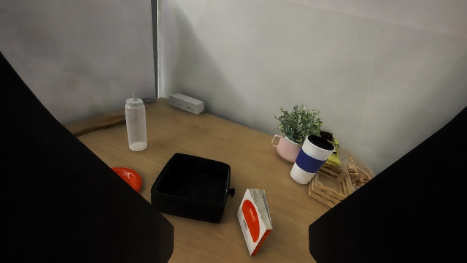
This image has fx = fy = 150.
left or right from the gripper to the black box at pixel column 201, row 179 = left
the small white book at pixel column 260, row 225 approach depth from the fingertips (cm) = 22.1
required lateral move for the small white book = right
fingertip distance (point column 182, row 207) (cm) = 31.1
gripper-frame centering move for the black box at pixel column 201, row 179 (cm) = left: 9.8, down: 6.5
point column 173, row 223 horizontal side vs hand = left
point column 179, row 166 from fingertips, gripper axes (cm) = left: 16.7, down: 3.2, forward: 38.6
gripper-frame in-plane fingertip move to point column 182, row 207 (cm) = left: 11.7, down: 10.1
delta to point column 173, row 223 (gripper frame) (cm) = left: 13.5, down: 13.5, forward: 26.9
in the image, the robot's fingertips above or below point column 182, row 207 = below
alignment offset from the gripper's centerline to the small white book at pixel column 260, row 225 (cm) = right: 4.6, down: 11.2
